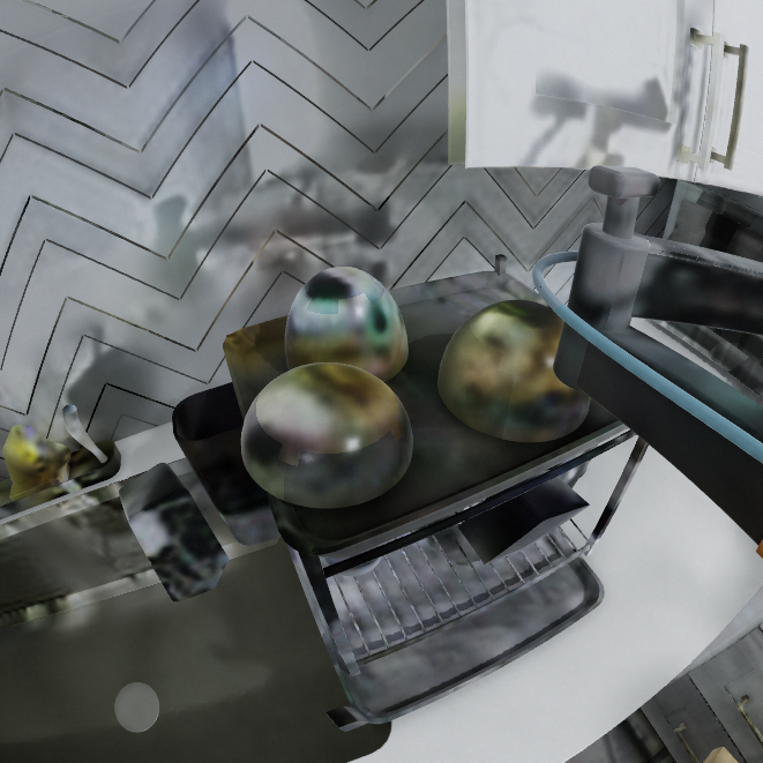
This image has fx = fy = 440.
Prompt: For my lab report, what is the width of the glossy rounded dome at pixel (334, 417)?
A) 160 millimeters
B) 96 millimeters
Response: B

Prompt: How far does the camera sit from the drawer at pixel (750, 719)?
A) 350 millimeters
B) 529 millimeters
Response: B

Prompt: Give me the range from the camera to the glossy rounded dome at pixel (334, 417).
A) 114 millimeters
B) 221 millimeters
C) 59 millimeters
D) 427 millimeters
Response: B

